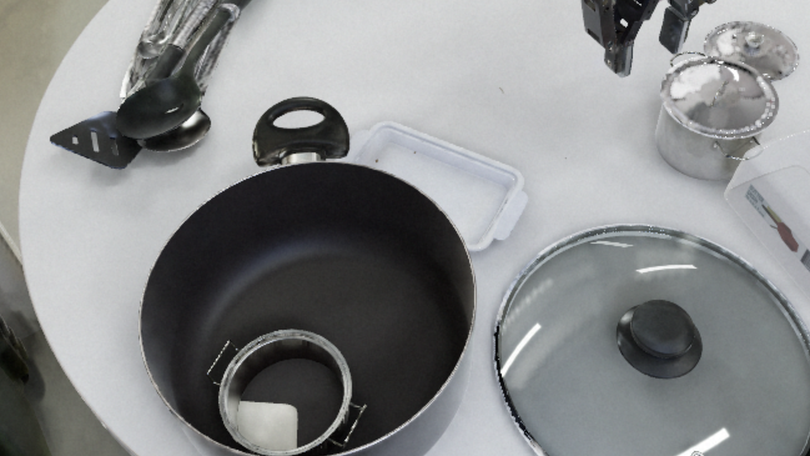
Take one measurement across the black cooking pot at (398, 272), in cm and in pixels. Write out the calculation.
Real span ≈ 25.5 cm
Edge pixels: (168, 238), (436, 443)
Apparent span = √((436 − 168)² + (443 − 238)²) = 337 px
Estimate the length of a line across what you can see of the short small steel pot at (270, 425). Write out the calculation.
Real span ≈ 10.0 cm
Edge pixels: (221, 417), (350, 372)
Apparent span = √((350 − 221)² + (417 − 372)²) = 137 px
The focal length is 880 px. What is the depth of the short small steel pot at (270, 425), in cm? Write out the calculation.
Distance = focal length × real span / apparent span = 880 × 10.0 / 137 = 64.2 cm
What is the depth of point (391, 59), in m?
0.951
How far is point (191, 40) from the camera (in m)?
0.970
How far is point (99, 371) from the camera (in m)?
0.729
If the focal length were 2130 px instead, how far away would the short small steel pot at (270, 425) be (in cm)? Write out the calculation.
Distance = focal length × real span / apparent span = 2130 × 10.0 / 137 = 155.5 cm
